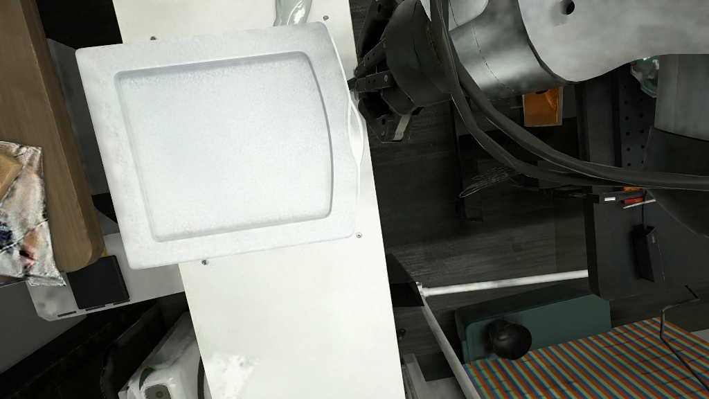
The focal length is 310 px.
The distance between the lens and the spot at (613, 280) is 1.8 ft.
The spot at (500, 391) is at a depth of 3.6 ft.
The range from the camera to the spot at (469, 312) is 4.3 ft.
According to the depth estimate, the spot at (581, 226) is 4.6 ft from the camera.
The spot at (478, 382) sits 3.7 ft from the camera.
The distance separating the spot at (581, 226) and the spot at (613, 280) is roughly 3.3 ft.
